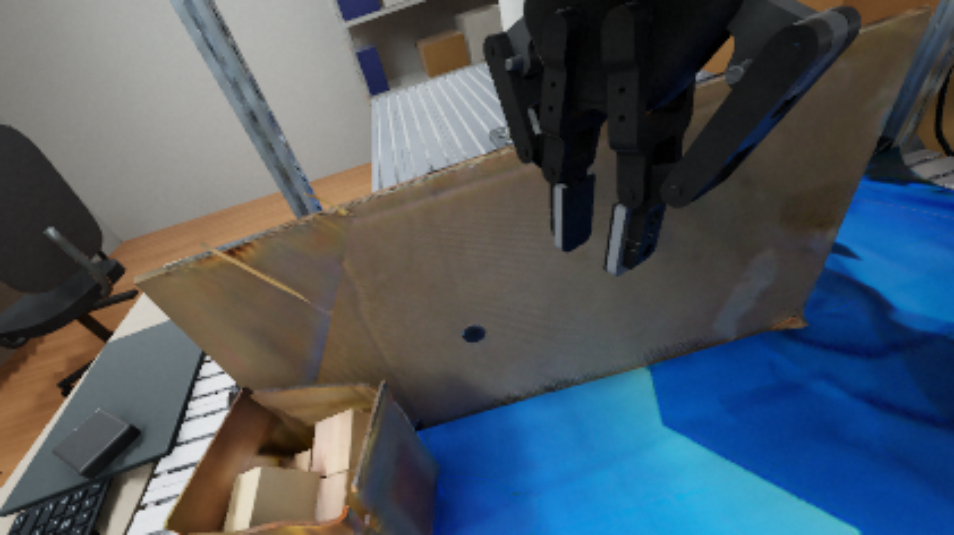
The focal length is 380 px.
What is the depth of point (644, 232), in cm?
16.6
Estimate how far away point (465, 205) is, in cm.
28.6
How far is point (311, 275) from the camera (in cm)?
30.1
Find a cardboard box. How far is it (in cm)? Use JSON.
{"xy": [202, 504], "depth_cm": 28.2}
